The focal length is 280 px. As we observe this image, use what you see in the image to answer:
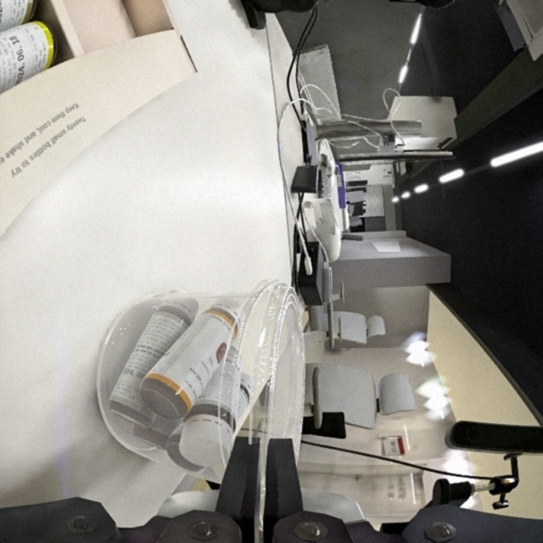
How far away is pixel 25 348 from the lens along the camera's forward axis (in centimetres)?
7.6

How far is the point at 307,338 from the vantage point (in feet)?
5.685

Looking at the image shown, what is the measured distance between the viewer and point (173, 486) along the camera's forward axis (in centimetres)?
14.8

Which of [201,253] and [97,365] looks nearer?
[97,365]

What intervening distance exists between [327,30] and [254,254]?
2.494 ft

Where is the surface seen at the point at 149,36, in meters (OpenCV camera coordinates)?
(-0.065, -0.124, 0.102)

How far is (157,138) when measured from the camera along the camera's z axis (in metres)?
0.159

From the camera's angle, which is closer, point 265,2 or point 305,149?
point 265,2

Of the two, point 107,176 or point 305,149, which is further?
point 305,149

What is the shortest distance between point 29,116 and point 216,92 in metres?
0.225

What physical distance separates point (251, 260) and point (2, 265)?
0.262 metres

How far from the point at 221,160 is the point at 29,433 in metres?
0.253

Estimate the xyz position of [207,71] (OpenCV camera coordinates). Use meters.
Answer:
(-0.061, -0.191, 0.216)

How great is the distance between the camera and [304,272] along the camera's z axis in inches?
22.27

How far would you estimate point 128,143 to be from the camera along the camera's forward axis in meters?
0.134

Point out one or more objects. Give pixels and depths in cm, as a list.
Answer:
- dark rectangular box [310, 176]: 55.7 cm

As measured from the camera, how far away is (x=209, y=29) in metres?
0.211

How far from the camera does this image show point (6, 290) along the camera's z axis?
70mm
